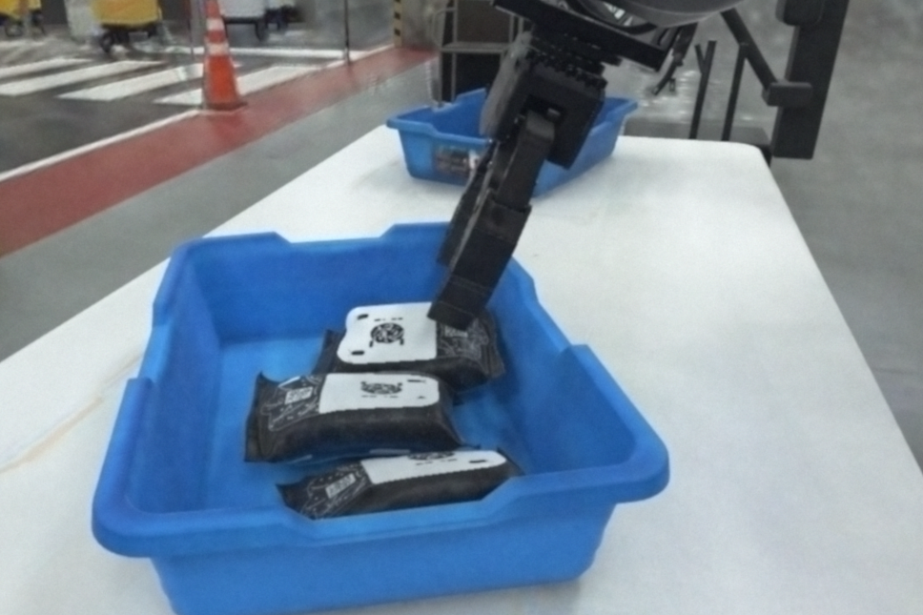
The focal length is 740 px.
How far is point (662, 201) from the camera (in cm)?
87.8
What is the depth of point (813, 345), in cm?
55.4
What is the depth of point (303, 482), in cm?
38.0
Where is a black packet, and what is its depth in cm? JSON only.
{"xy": [358, 412], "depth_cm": 38.8}
